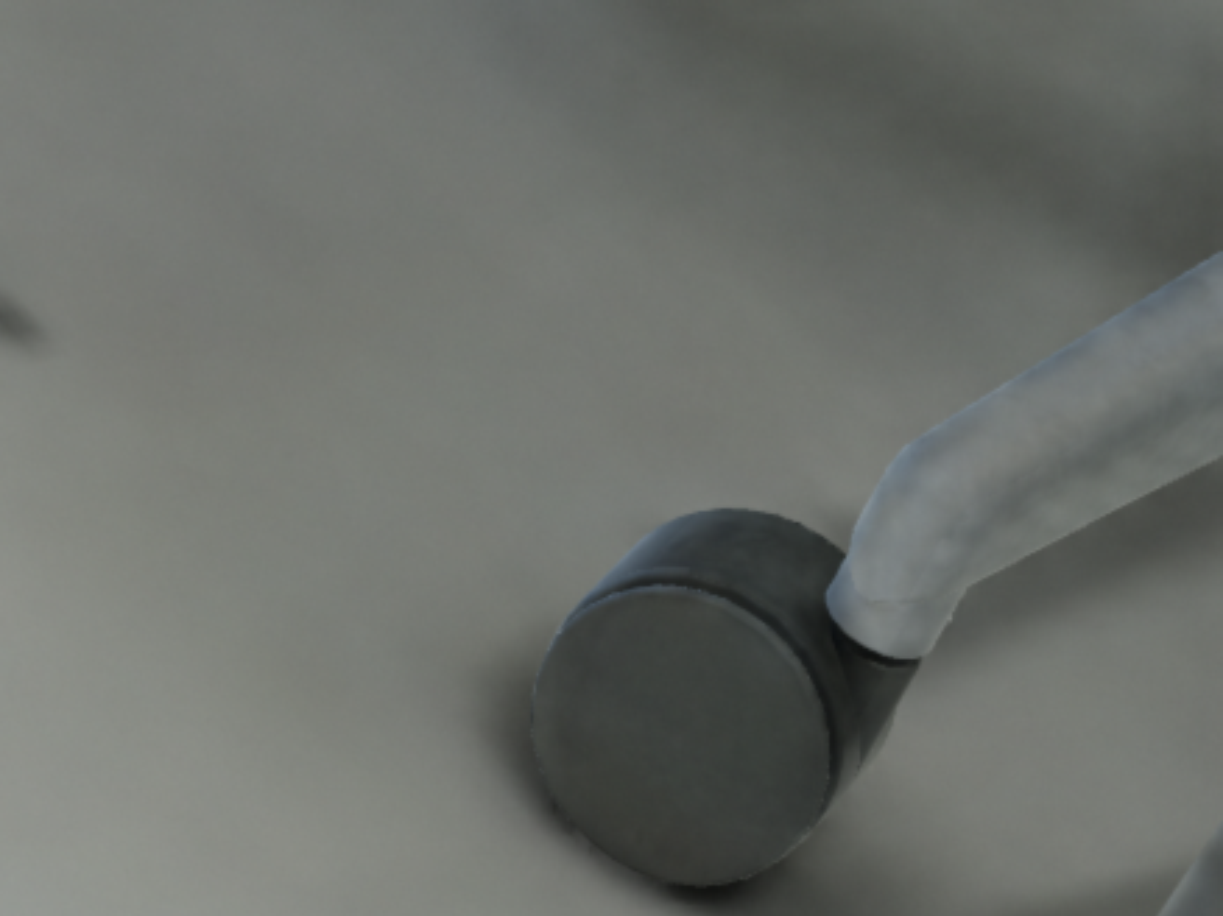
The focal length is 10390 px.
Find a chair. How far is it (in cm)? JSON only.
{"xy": [688, 638], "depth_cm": 208.7}
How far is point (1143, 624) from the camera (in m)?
2.278
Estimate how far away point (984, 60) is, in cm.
245.5
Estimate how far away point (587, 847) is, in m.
2.118
